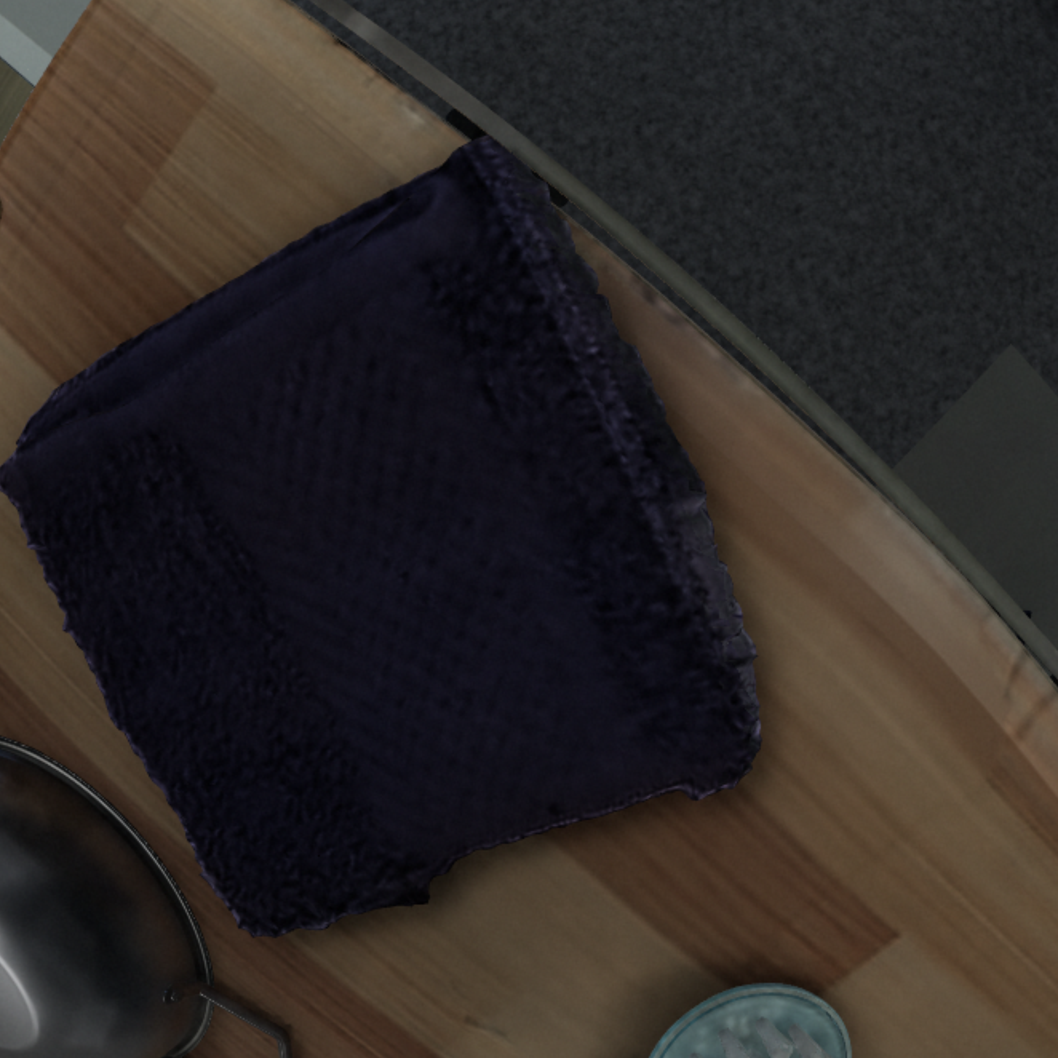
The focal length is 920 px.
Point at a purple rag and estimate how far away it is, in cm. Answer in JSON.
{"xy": [518, 596], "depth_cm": 13.6}
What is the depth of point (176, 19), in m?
0.128
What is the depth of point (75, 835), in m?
0.168
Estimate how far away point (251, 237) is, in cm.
13.7
